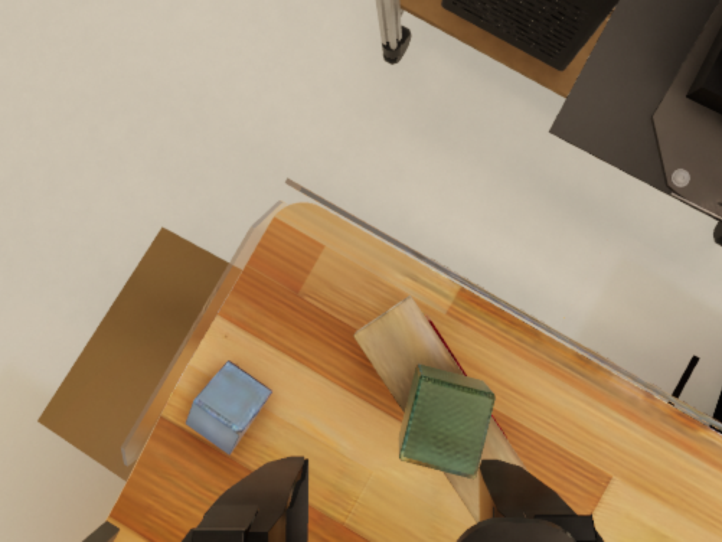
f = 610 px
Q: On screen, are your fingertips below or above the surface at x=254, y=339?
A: Below.
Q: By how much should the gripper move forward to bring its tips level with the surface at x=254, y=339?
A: Approx. 15.3 cm.
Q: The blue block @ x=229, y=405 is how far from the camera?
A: Approx. 30.3 cm.
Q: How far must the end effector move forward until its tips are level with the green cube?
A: Approx. 4.6 cm.
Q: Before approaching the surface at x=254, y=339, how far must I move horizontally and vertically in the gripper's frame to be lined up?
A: 7.4 cm left, 2.1 cm up.
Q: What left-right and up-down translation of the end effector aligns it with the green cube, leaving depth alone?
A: 1.6 cm right, 0.7 cm up.
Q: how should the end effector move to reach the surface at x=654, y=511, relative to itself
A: 13.3 cm right, 6.5 cm down, 14.7 cm forward.
